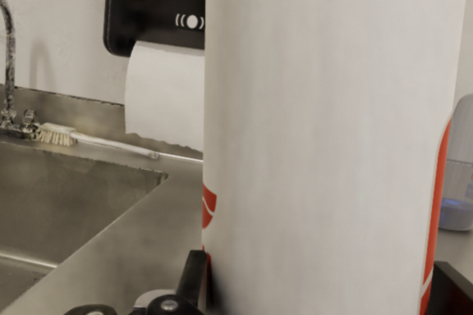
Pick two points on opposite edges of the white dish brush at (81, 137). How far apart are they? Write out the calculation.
Physical size ≈ 23.0 cm
Opposite edges: (41, 131), (148, 149)
Size in pixels = sqrt((148 - 41)^2 + (149 - 131)^2) = 109 px
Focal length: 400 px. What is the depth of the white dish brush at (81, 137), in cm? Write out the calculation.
Depth = focal length * physical size / size in pixels = 400 * 23.0 / 109 = 84.4 cm
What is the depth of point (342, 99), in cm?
11.0
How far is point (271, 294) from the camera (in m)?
0.12
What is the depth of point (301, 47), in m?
0.11
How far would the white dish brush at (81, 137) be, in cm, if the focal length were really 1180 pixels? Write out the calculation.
Depth = focal length * physical size / size in pixels = 1180 * 23.0 / 109 = 249.0 cm
